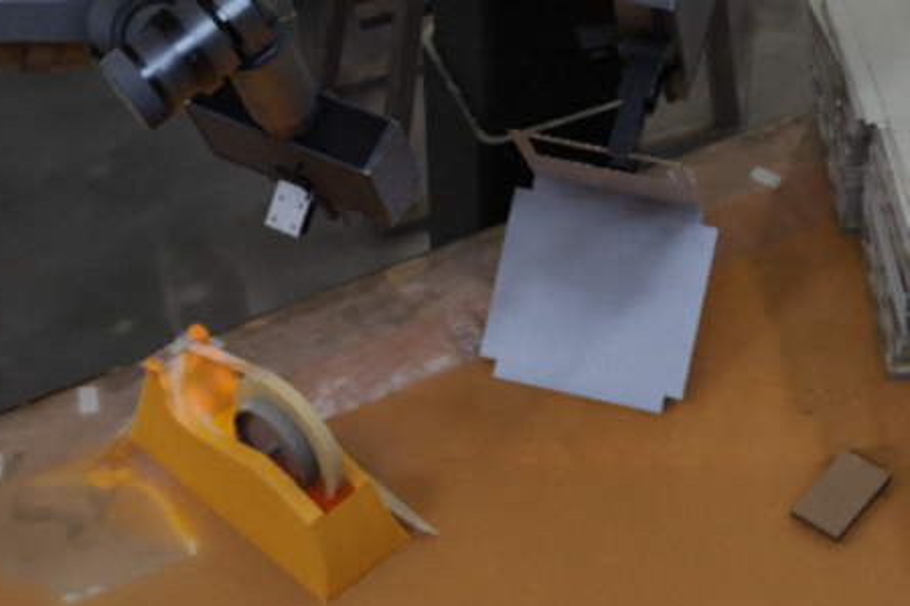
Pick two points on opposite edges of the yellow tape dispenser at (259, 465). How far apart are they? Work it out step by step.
Physical size ≈ 22.0 cm
Edge pixels: (145, 372), (378, 563)
Apparent size = √((378 − 145)² + (563 − 372)²) = 301 px
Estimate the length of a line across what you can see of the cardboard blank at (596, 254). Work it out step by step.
Physical size ≈ 17.4 cm
Edge pixels: (569, 392), (614, 170)
Apparent size = √((614 − 569)² + (392 − 170)²) = 227 px
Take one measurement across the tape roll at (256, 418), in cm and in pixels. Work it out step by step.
Physical size ≈ 10.8 cm
Edge pixels: (237, 385), (342, 490)
Apparent size = √((342 − 237)² + (490 − 385)²) = 148 px
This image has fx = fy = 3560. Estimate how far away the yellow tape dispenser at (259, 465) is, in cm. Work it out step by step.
Distance = focal length × physical size / apparent size = 3560 × 22.0 / 301 = 260.2 cm
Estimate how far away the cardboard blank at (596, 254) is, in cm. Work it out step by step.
Distance = focal length × physical size / apparent size = 3560 × 17.4 / 227 = 272.9 cm
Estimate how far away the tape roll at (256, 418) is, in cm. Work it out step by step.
Distance = focal length × physical size / apparent size = 3560 × 10.8 / 148 = 259.8 cm
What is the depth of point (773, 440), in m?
2.62
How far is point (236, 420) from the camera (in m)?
2.55
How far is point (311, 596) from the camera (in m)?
2.54
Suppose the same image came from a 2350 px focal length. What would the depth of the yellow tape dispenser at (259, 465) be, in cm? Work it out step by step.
Distance = focal length × physical size / apparent size = 2350 × 22.0 / 301 = 171.8 cm
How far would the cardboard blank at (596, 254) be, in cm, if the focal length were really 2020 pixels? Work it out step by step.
Distance = focal length × physical size / apparent size = 2020 × 17.4 / 227 = 154.8 cm
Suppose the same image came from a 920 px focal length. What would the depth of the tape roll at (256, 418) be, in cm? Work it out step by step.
Distance = focal length × physical size / apparent size = 920 × 10.8 / 148 = 67.1 cm
